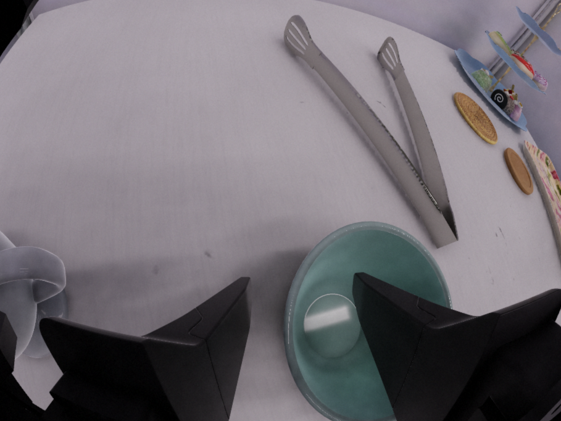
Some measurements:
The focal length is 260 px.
Prompt: How far back from the lens is pixel (x=225, y=130)? Roughly is fine. Reply in plain English.
Response: Its depth is about 0.19 metres.

Prompt: How far is the plain brown coaster at (x=510, y=155) away from the floral tray at (x=557, y=197)? Roughly is fine. Reply in plain English.
Response: Just about 0.28 metres.

Prompt: What distance is the plain brown coaster at (x=510, y=155) from the camera at? Roughly is fine. Reply in plain English.
Response: 0.31 metres, roughly.

Prompt: camera to the woven tan coaster at (x=470, y=107) distance pls
Roughly is fine. Reply in plain English.
Response: About 0.33 metres.

Prompt: Distance, pixel (x=416, y=230) to the woven tan coaster at (x=470, y=107)? Roughly is fine. Reply in plain English.
Response: Around 0.31 metres, point to point.

Prompt: From the camera, how far is pixel (x=416, y=230)? Roughly is fine. Reply in plain English.
Response: 0.20 metres or so.

